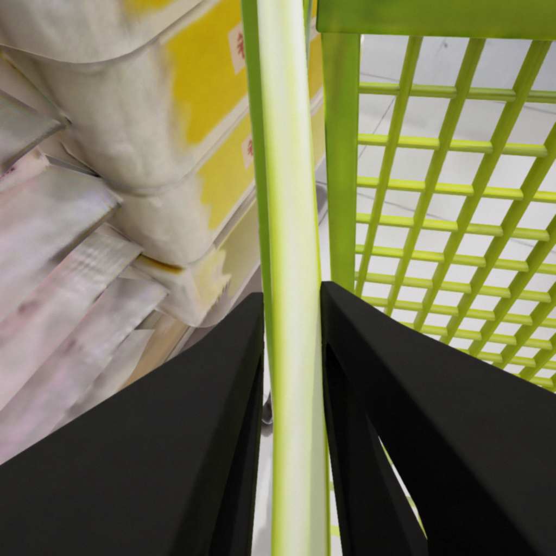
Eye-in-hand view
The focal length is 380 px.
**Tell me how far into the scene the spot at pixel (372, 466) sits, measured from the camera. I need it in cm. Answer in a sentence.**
From the lens, the spot at pixel (372, 466) is about 6.6 centimeters away.

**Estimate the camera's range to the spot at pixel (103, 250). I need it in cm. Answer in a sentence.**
The camera is separated from the spot at pixel (103, 250) by 44.5 centimeters.

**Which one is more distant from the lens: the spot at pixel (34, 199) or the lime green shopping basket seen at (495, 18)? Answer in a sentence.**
In this photo, of the spot at pixel (34, 199) and the lime green shopping basket seen at (495, 18), the more distant one is the spot at pixel (34, 199).

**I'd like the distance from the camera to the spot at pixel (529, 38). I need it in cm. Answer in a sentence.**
From where the picture was taken, the spot at pixel (529, 38) is about 13.9 centimeters away.

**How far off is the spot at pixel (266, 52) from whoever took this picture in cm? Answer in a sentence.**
In camera coordinates, the spot at pixel (266, 52) has a depth of 9.6 centimeters.

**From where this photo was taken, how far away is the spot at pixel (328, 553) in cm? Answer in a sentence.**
From the lens, the spot at pixel (328, 553) is about 7.4 centimeters away.

